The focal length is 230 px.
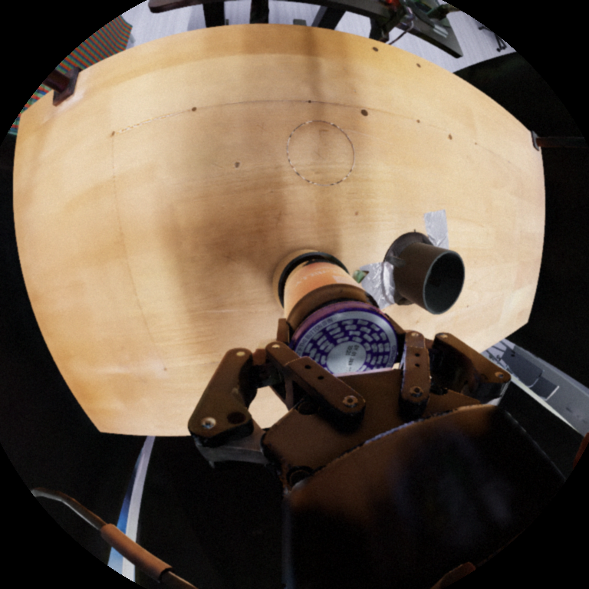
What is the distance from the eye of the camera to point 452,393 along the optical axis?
73 mm

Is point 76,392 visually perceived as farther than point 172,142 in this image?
Yes

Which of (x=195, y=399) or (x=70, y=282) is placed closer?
(x=70, y=282)

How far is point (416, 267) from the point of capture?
23.1 centimetres

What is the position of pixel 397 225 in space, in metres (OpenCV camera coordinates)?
(0.132, -0.089, 0.261)

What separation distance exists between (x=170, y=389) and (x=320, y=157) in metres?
0.356

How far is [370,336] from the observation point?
0.121 m

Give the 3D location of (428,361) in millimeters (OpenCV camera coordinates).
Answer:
(60, 30, 87)

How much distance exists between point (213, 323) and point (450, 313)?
38.0cm

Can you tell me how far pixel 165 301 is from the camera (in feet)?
0.761

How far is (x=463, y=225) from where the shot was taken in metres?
0.285

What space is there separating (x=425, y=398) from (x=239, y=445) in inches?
2.64

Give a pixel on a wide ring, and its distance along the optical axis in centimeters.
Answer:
(288, 259), 23.2 centimeters

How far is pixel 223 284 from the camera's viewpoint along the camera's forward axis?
9.51 inches

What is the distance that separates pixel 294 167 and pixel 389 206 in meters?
0.126

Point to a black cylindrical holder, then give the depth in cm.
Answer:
(411, 264), 23.9 cm

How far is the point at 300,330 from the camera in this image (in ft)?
0.399

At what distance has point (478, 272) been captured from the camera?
0.324m

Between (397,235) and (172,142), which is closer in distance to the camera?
(172,142)
